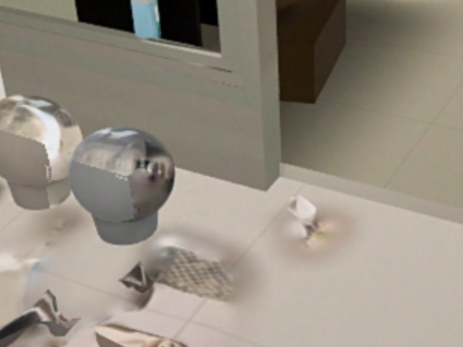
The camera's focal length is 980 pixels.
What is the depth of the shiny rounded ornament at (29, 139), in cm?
251.3
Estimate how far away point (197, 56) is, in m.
2.42
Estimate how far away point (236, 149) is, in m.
2.50
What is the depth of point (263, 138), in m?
2.44
